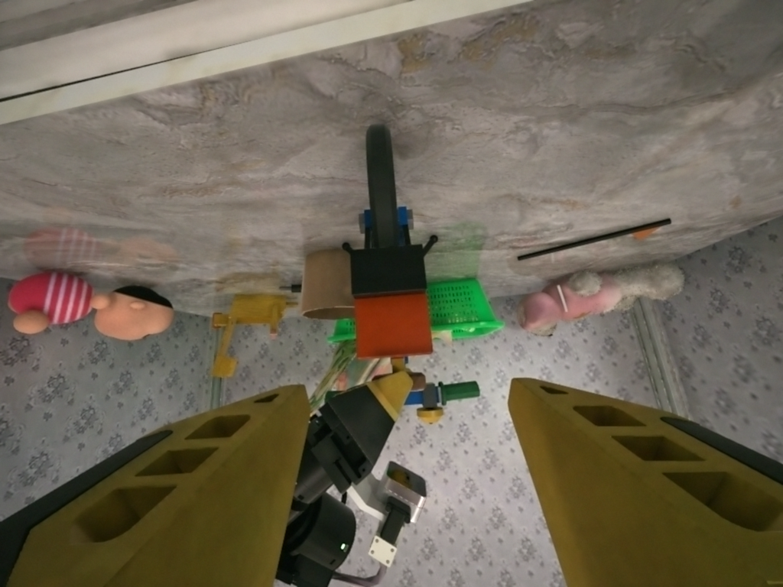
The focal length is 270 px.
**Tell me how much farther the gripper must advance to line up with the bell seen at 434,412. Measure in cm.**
approximately 18cm

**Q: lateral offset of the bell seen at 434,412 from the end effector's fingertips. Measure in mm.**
48mm to the right

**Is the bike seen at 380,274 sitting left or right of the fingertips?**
left

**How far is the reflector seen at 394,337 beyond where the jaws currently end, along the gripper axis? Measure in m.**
approximately 0.03m

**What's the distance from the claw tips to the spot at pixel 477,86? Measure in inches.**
approximately 7in

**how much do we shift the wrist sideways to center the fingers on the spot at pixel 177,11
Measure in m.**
0.11m to the left

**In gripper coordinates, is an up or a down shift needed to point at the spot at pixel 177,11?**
up

